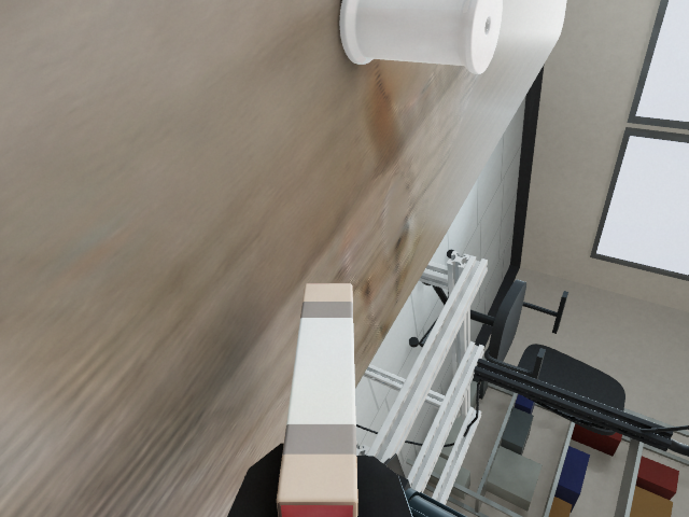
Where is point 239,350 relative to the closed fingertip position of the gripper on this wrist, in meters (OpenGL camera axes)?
(-0.033, 0.020, -0.056)

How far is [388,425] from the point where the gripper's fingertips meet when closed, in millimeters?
325

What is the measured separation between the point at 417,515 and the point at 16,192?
35.9 cm

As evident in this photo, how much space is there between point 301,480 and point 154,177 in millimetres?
81

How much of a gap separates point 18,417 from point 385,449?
1.135 ft

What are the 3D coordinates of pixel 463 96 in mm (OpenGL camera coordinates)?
(75, 102, -299)

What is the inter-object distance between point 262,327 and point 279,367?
27 mm

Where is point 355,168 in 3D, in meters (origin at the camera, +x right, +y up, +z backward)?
(0.005, 0.039, -0.208)

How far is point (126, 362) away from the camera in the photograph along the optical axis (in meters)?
0.13

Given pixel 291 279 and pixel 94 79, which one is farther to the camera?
pixel 291 279

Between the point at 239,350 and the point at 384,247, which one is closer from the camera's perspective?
the point at 239,350

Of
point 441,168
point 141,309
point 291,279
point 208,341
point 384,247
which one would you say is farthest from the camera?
point 441,168

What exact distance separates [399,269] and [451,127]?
0.313 feet

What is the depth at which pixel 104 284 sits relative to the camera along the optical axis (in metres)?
0.12

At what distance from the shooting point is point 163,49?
0.11 metres

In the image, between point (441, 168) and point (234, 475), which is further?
point (441, 168)

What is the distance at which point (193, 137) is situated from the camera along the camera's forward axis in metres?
0.13

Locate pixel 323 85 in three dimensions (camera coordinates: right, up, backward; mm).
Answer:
(-8, 63, -172)

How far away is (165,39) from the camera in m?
0.11

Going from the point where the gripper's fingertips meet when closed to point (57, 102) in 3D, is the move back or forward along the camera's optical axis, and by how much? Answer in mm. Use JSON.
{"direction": "back", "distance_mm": 18}

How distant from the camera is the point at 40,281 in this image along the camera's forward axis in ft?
0.34

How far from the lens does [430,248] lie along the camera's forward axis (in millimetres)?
323

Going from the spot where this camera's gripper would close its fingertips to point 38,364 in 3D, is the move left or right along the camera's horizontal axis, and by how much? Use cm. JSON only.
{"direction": "left", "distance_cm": 6.4}

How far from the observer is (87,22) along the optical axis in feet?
0.32

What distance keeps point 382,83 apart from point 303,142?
0.06 metres

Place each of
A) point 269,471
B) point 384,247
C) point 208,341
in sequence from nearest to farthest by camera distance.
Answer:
point 269,471, point 208,341, point 384,247

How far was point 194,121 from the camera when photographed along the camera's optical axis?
12.7 cm
